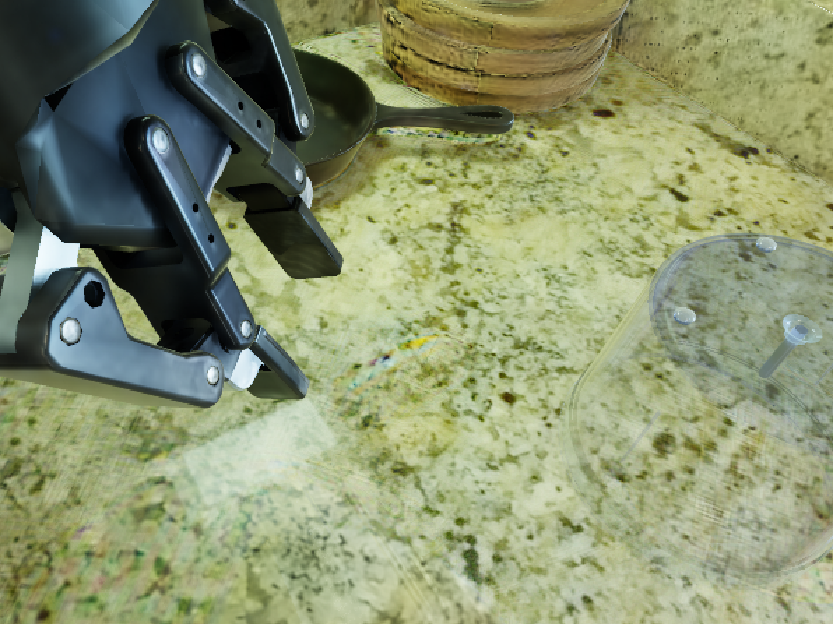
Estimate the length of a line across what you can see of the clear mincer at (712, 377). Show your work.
Physical size ≈ 15.5 cm
Opposite edges: (712, 236), (712, 587)
Size in pixels = 587 − 236 = 351 px
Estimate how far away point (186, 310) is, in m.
0.186
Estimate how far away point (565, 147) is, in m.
0.529
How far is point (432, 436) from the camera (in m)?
0.359
